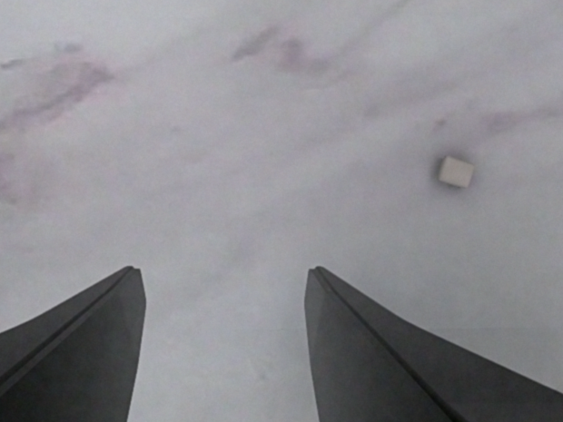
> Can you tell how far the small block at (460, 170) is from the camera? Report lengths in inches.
about 10.2 inches
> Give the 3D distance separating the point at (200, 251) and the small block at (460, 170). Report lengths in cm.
about 12.4 centimeters
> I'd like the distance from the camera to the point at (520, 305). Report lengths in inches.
about 11.0 inches
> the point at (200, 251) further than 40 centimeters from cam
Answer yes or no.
no
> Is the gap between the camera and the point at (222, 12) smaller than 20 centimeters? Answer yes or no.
no
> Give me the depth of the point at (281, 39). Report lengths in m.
about 0.251 meters
